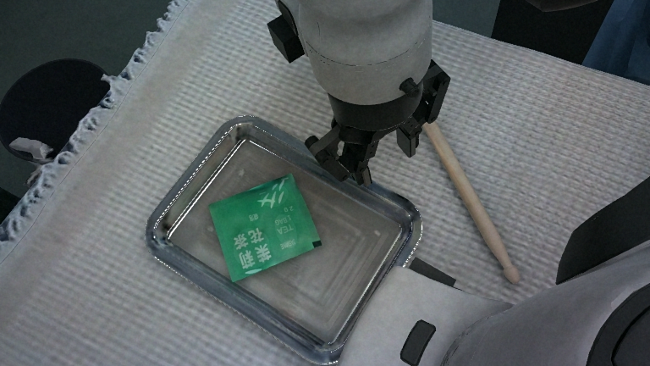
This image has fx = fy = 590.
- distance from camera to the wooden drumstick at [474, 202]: 23.7 inches
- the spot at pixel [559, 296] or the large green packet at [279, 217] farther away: the large green packet at [279, 217]
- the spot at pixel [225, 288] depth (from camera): 23.2 inches
